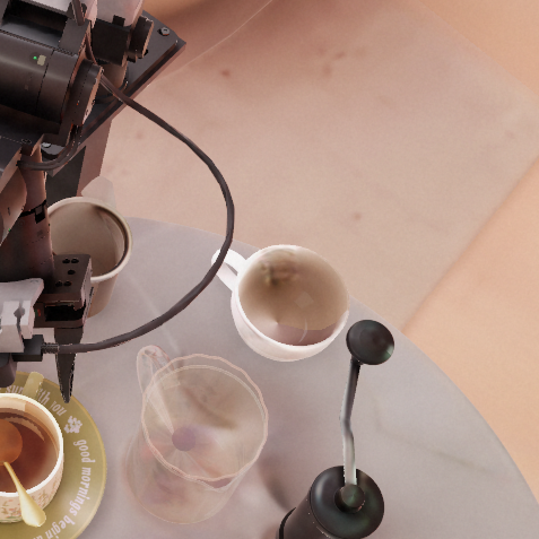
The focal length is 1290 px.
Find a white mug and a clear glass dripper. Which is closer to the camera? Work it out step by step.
White mug: at (290, 294), depth ≈ 117.3 cm
Clear glass dripper: at (205, 389), depth ≈ 102.5 cm
Comparison: 102.5 < 117.3
Answer: clear glass dripper
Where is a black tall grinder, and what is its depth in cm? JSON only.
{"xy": [331, 514], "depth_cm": 93.1}
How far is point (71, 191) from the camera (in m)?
1.396
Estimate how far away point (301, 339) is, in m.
1.156
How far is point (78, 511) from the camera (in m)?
1.045
